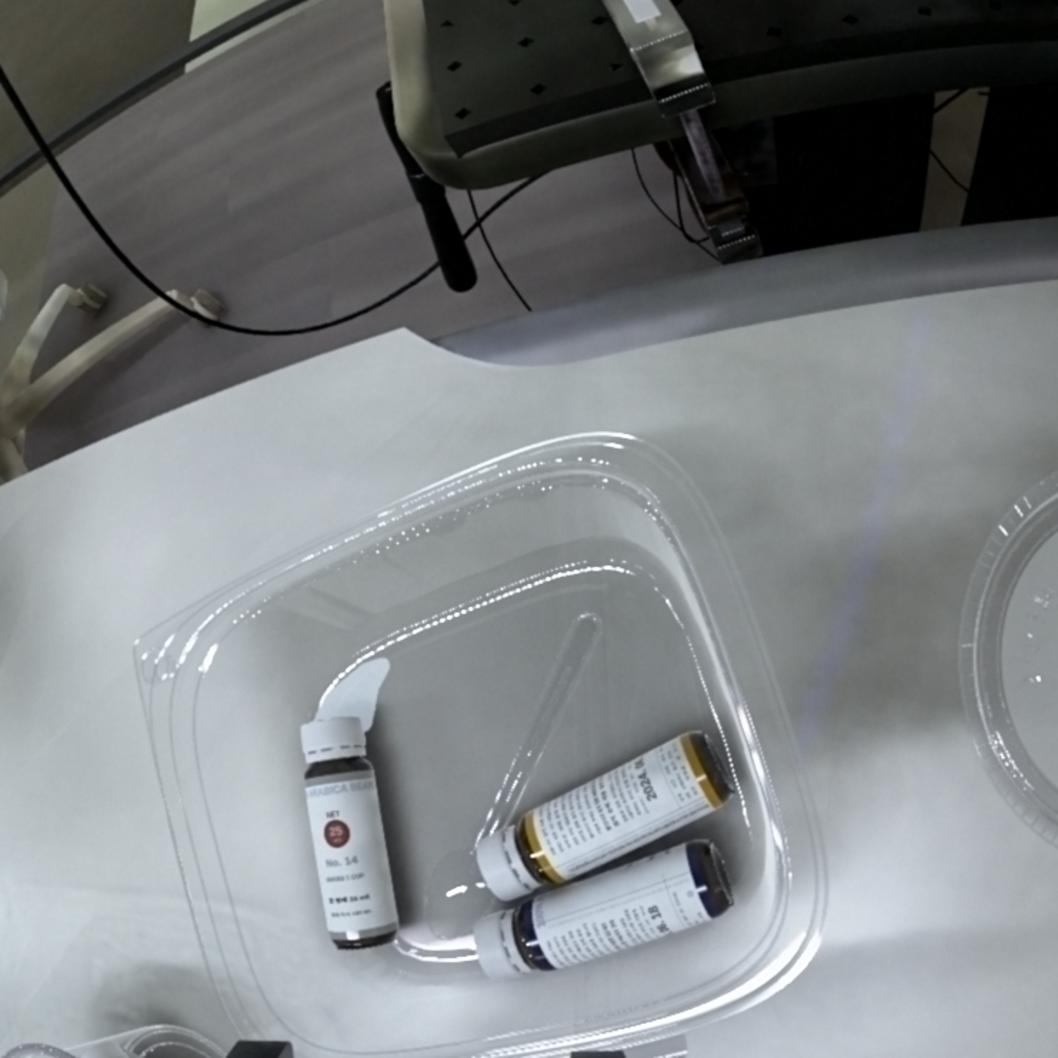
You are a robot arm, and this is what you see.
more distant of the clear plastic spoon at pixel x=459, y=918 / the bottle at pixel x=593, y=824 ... the clear plastic spoon
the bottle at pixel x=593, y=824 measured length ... 6 cm
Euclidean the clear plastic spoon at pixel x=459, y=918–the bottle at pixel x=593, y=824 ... 7 cm
